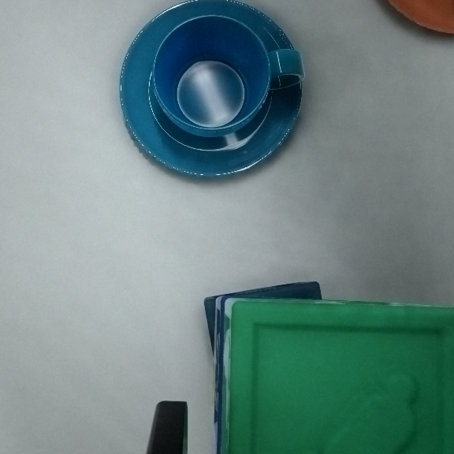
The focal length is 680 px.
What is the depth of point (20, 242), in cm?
37.3
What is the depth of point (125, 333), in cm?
36.7
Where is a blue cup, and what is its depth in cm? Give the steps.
Pixel: (205, 83)
Edge pixels: (163, 111), (259, 37)
Span in pixels = sqrt((259 - 163)^2 + (111 - 37)^2) = 121 px
True span ≈ 5.9 cm
Distance = focal length * true span / span in pixels = 680 * 5.9 / 121 = 33.2 cm
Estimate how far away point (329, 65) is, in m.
0.37
